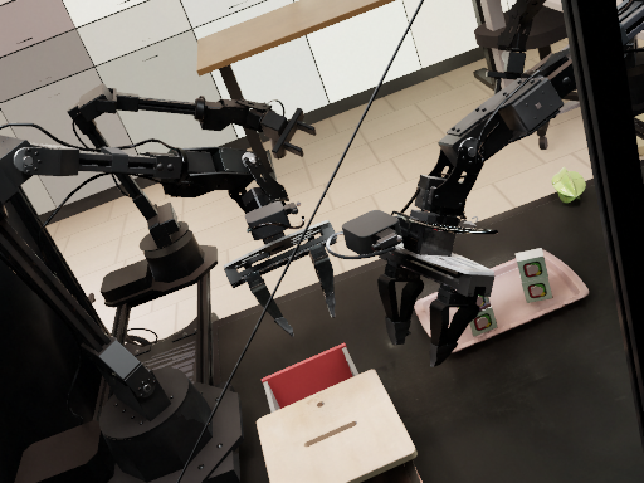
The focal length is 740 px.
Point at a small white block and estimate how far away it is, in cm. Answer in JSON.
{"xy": [533, 272], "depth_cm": 100.8}
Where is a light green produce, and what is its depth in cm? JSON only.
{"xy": [566, 191], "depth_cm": 121.5}
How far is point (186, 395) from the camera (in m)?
0.93
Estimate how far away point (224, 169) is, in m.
0.94
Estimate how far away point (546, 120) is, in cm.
73.7
